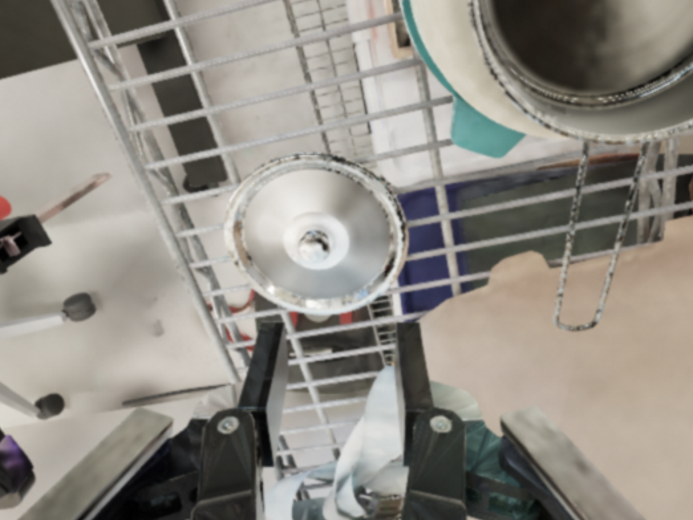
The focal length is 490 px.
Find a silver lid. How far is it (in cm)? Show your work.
Pixel: (329, 231)
Endpoints: (224, 232), (408, 232)
Apparent span = 408 − 224 = 184 px
Real span ≈ 9.8 cm
Distance = focal length × real span ÷ apparent span = 490 × 9.8 ÷ 184 = 26.1 cm
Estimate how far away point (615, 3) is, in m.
0.15
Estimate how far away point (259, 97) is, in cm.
23.2
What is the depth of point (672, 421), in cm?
22.2
